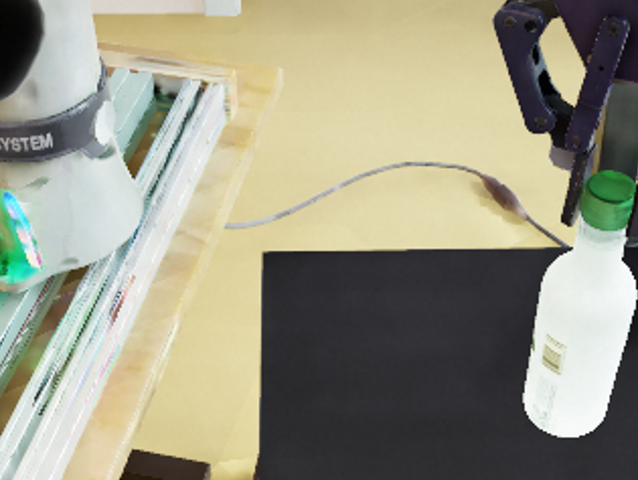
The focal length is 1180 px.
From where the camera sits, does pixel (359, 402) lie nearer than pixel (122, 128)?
Yes.
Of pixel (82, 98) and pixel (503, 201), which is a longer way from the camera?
pixel (503, 201)
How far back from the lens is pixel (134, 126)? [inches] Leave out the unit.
45.1
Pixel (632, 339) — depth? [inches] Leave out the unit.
37.6
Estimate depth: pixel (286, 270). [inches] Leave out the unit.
39.8
